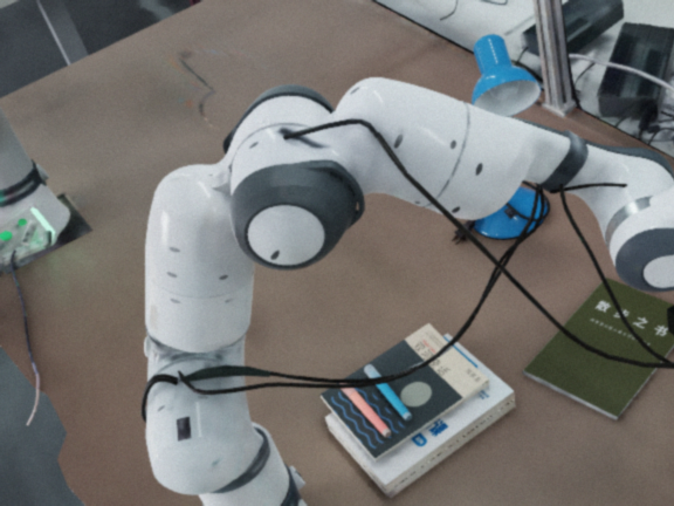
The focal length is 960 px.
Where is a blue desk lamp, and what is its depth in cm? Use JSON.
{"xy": [507, 86], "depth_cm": 153.3}
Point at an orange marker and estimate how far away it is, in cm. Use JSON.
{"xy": [377, 419], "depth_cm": 141.9}
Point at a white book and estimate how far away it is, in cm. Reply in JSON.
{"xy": [433, 433], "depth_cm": 141.6}
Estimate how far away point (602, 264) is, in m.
1.668
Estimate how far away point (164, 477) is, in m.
1.017
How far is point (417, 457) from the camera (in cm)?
139.0
